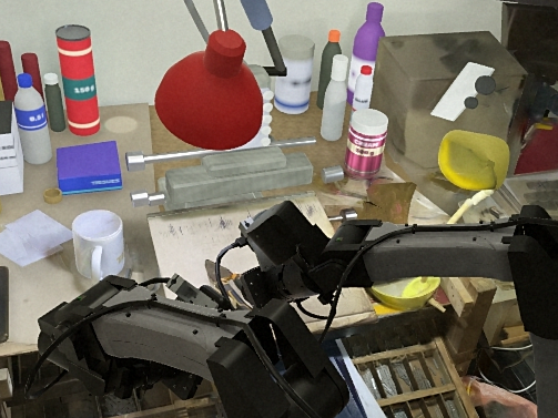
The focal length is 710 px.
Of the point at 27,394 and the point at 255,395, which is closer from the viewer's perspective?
the point at 255,395

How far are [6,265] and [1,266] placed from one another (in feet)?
0.06

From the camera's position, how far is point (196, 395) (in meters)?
1.35

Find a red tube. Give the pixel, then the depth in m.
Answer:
[79,79], 1.525 m

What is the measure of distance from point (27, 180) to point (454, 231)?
3.214 feet

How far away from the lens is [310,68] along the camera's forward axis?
1711 millimetres

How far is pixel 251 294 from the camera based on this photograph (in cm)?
98.0

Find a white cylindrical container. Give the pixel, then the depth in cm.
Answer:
[293,51], 166.6 cm

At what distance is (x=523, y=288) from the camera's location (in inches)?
29.21

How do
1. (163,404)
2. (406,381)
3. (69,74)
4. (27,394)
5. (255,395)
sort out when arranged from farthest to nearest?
(69,74) > (406,381) > (163,404) > (27,394) > (255,395)

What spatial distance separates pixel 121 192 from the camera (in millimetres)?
1463

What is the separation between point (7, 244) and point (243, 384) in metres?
0.87

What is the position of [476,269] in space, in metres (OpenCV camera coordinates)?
(0.223, 0.069, 0.782)

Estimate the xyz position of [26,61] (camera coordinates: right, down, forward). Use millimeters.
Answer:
(-520, -305, 1530)

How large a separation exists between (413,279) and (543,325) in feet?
2.09

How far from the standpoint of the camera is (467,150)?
113.8 cm

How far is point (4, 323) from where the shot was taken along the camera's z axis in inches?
45.81

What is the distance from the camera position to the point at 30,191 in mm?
1447

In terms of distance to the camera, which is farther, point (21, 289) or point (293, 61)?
point (293, 61)
